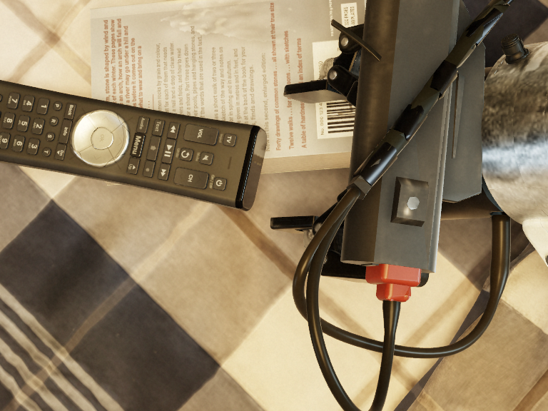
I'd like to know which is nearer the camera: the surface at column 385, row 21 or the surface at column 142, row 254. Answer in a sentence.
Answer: Between the surface at column 385, row 21 and the surface at column 142, row 254, the one more in the foreground is the surface at column 385, row 21.
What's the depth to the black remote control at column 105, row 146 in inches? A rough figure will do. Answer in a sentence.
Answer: The black remote control at column 105, row 146 lies at roughly 32 in from the camera.
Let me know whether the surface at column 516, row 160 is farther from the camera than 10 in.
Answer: yes
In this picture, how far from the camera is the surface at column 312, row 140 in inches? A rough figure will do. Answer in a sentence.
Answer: Measured from the camera, the surface at column 312, row 140 is 32 in away.
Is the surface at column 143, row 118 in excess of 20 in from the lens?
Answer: yes
